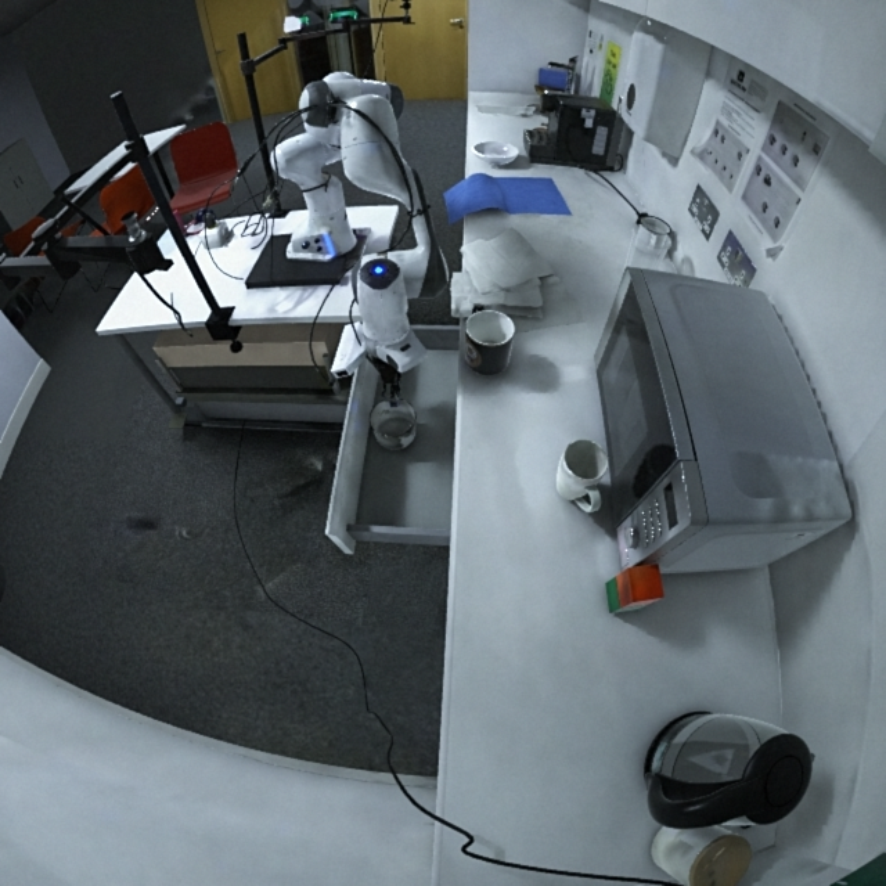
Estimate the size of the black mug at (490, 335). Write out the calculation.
Real span ≈ 12.5 cm
Opposite edges: (490, 310), (490, 375)
Span in the image = 375 - 310 = 65 px
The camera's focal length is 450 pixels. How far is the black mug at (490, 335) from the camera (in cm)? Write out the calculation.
Depth = focal length × real span / span in the image = 450 × 12.5 / 65 = 86.5 cm
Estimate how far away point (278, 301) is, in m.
1.190
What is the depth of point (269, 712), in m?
1.282
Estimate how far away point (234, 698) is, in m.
1.298
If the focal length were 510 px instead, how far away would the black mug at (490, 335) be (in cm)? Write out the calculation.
Depth = focal length × real span / span in the image = 510 × 12.5 / 65 = 98.1 cm
